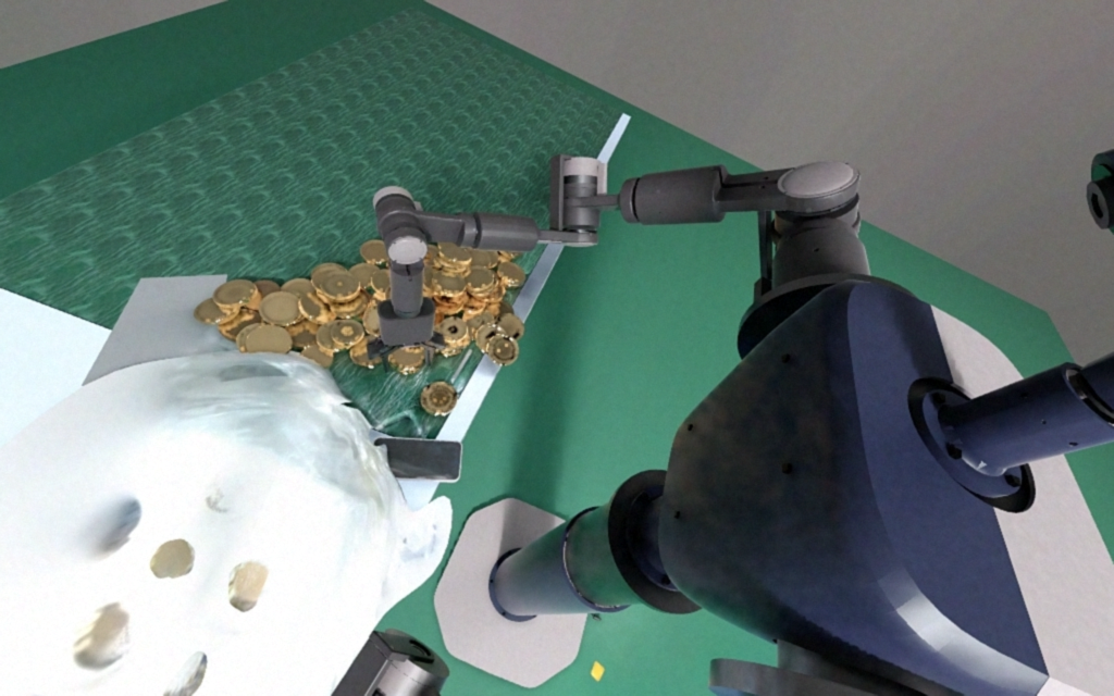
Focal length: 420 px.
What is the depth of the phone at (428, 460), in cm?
75.4
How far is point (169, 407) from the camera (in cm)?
65.8
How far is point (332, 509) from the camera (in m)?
0.633
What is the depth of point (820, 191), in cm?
51.3
